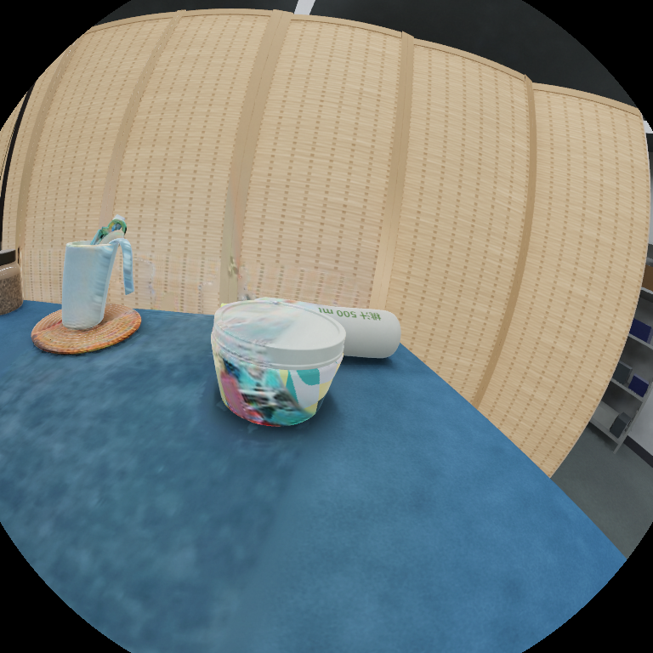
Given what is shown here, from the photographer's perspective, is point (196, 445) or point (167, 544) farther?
point (196, 445)

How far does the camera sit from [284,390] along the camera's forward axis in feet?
0.552

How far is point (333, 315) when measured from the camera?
0.968ft

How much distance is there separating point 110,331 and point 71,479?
207mm

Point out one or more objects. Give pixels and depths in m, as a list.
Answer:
- orange woven coaster (93, 340): 0.208 m
- light blue mug (87, 267): 0.206 m
- round tub (293, 391): 0.171 m

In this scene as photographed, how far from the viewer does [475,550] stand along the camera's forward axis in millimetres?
98

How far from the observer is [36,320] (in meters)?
0.205

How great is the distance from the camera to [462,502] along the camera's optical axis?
0.137m

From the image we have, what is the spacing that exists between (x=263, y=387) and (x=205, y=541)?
103 millimetres

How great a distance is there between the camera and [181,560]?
7.4cm

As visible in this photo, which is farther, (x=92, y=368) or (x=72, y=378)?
(x=92, y=368)

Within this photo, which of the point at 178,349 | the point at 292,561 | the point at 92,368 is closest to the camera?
the point at 292,561

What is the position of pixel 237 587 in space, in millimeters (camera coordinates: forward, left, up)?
(70, 40, -117)

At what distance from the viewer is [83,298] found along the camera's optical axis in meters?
0.211

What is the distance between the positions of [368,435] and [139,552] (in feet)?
0.589

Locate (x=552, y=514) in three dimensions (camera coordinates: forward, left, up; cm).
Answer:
(11.2, -17.8, -14.9)

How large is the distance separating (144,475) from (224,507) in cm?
5.3

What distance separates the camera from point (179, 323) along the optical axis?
31.9 cm
